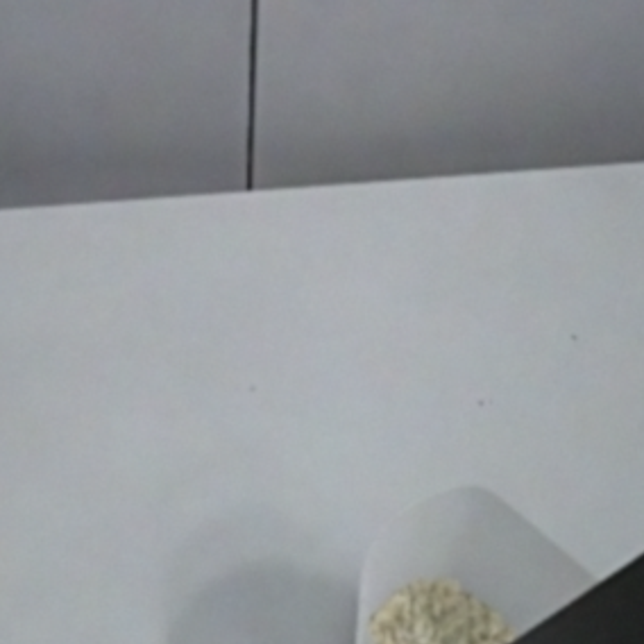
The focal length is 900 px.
Query: whats closer to the camera the point at (182, 588) or the point at (536, 413)
a: the point at (182, 588)
b: the point at (536, 413)
Result: a: the point at (182, 588)
Query: How far off is the point at (631, 255) from whoever took this picture?
a: 83.5 centimeters
b: 44.3 centimeters
Result: b: 44.3 centimeters
Query: Is it more than 20 centimeters from the camera to the point at (241, 257)?
a: No
b: Yes
Result: b: Yes
